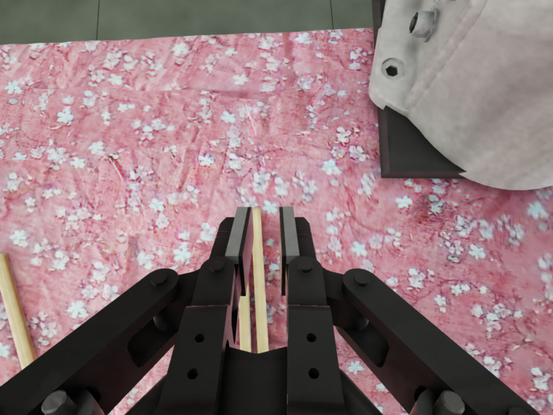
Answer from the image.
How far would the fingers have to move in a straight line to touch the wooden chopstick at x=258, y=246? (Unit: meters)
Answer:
0.057 m
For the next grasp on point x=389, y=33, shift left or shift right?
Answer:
right
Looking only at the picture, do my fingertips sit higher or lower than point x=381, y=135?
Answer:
lower
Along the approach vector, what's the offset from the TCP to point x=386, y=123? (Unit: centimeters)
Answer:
8.6 cm
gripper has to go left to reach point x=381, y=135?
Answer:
nope
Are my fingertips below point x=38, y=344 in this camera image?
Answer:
nope
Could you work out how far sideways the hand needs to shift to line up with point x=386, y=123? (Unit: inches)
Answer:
3.1 in to the right
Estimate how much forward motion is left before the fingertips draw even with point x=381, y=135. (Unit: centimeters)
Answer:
9.1 cm
